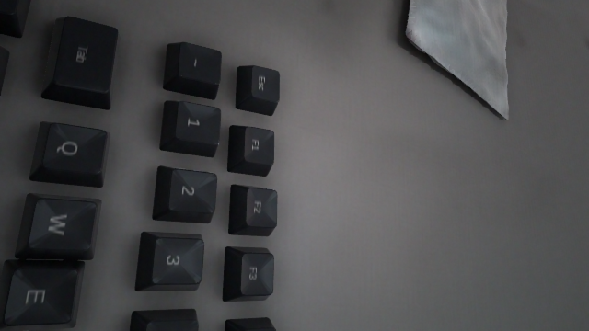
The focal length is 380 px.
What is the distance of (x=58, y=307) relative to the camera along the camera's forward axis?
3.62 inches

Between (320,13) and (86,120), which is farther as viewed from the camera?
(320,13)

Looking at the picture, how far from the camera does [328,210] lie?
14.5 cm

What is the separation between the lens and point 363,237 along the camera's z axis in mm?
150

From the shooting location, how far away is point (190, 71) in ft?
0.403

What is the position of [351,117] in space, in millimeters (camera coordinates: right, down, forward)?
(24, -21, 162)

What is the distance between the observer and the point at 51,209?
96mm

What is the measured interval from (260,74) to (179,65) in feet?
0.093

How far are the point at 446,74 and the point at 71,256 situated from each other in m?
0.186

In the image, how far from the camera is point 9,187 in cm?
9.9

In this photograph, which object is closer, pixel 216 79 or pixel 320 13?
pixel 216 79

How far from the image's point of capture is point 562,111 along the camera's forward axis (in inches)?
10.01

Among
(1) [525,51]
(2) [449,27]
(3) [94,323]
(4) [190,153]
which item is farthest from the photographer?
(1) [525,51]

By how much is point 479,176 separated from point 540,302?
0.071 m

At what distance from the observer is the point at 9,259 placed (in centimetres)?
9.5

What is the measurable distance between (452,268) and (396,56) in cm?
10.2

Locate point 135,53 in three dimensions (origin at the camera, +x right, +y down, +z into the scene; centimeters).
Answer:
(-5.1, -3.6, 12.3)
